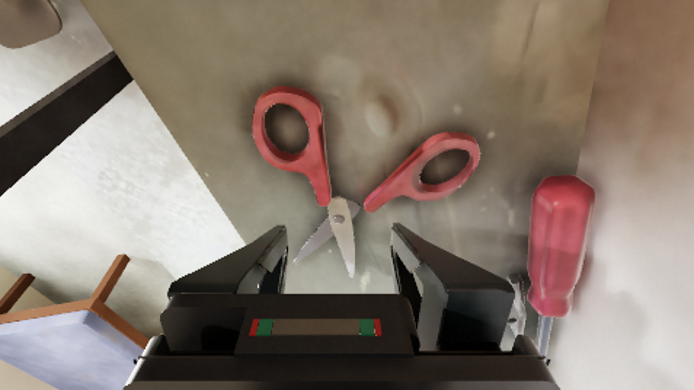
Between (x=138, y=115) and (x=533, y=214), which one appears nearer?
(x=533, y=214)

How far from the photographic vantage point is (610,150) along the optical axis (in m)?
0.145

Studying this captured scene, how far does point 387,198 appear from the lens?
17.7cm

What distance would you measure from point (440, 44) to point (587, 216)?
0.327 ft

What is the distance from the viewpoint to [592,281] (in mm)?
183

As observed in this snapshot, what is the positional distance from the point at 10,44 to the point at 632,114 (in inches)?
81.21

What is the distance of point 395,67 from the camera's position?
0.141 metres

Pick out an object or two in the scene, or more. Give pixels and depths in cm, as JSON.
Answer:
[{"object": "red handled screwdriver", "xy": [571, 200], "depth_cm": 15.8}, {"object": "red scissors", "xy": [313, 159], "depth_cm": 16.1}]

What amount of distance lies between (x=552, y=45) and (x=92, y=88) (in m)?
0.570

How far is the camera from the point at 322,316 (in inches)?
3.74

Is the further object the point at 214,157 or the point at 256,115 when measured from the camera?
the point at 214,157

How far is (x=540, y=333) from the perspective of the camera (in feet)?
0.813

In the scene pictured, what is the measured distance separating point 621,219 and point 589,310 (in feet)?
0.235

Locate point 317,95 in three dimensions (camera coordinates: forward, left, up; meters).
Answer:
(0.149, 0.013, 0.042)

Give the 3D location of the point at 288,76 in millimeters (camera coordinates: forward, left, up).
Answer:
(144, 24, 48)

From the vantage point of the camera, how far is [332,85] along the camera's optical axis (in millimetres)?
146

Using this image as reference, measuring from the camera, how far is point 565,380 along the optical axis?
0.849 ft

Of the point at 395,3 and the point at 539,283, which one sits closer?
the point at 395,3
